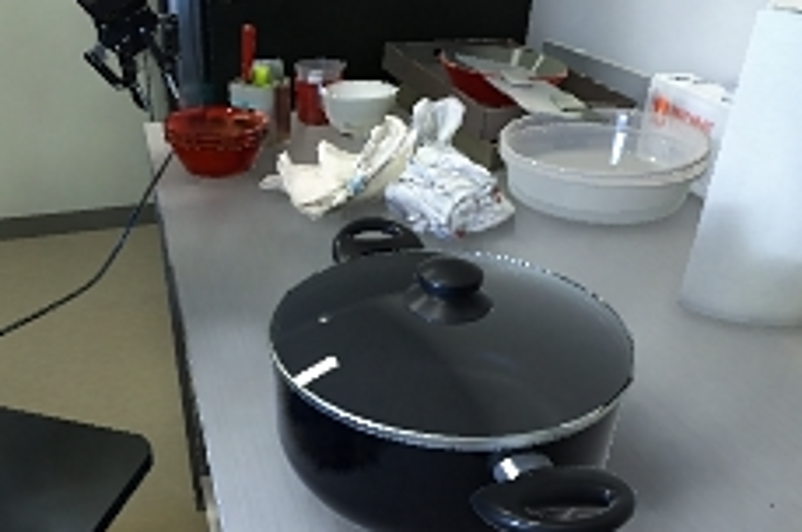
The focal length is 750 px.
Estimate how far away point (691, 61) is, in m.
1.113
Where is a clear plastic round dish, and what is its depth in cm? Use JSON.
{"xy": [667, 201], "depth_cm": 92.3}
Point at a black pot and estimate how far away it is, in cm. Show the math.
Pixel: (439, 491)
Edge pixels: (283, 450), (629, 485)
Apparent size = sqrt((629 - 283)**2 + (485 - 450)**2) = 348 px
True size ~ 21.2 cm
Distance from the camera = focal length * true size / apparent size = 750 * 21.2 / 348 = 45.7 cm
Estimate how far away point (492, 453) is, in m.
0.419
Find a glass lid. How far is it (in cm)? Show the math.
Pixel: (429, 355)
Edge pixels: (266, 329), (637, 366)
Apparent size = sqrt((637 - 266)**2 + (366 - 329)**2) = 373 px
True size ~ 24.2 cm
Distance from the camera = focal length * true size / apparent size = 750 * 24.2 / 373 = 48.7 cm
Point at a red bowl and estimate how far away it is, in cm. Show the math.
Pixel: (208, 120)
Edge pixels: (161, 122), (265, 122)
Apparent size = 265 - 161 = 104 px
True size ~ 15.7 cm
Distance from the camera = focal length * true size / apparent size = 750 * 15.7 / 104 = 113.2 cm
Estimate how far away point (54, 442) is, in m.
0.630
